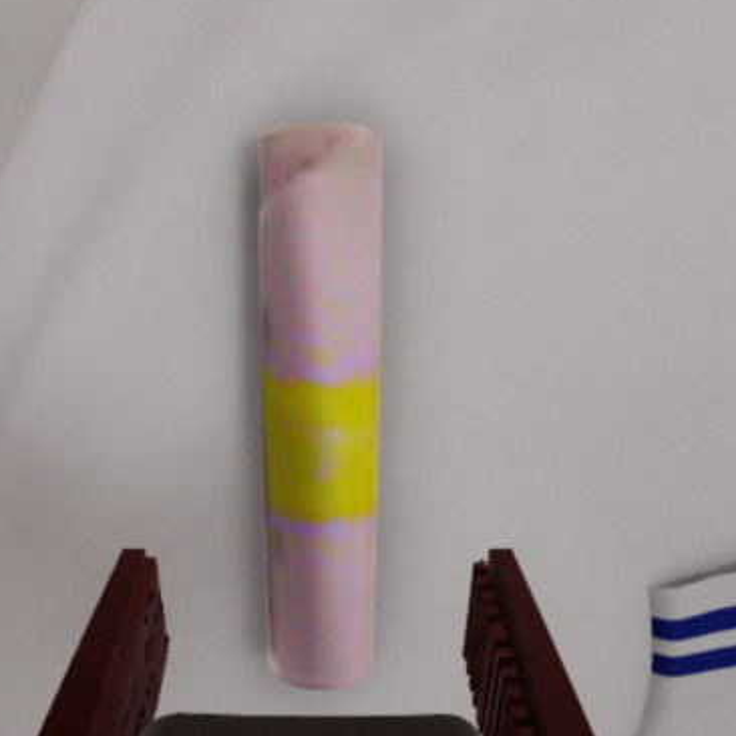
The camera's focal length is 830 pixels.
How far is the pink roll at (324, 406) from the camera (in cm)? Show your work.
Actual span: about 3.1 cm
Edges: (259, 406), (380, 406)
Apparent span = 380 - 259 = 121 px
Distance from the camera = focal length * actual span / apparent span = 830 * 3.1 / 121 = 21.3 cm
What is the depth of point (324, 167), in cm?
19.3
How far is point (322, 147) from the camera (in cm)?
19.2
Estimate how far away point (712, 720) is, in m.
0.262
